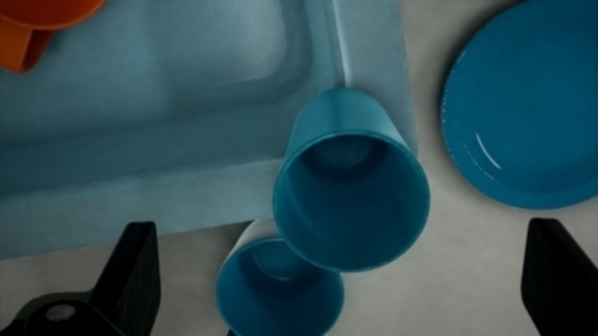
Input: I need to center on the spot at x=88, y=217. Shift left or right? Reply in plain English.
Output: It's left for the spot at x=88, y=217.
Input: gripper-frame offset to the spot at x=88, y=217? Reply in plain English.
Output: It's 8.3 centimetres left, 2.7 centimetres down and 6.7 centimetres forward in the gripper's frame.
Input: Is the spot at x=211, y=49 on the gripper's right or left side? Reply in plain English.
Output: Left!
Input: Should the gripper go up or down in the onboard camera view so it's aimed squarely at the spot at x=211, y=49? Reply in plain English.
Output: Move up in the image.
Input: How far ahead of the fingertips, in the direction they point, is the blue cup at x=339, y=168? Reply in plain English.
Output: 6.4 centimetres or so.
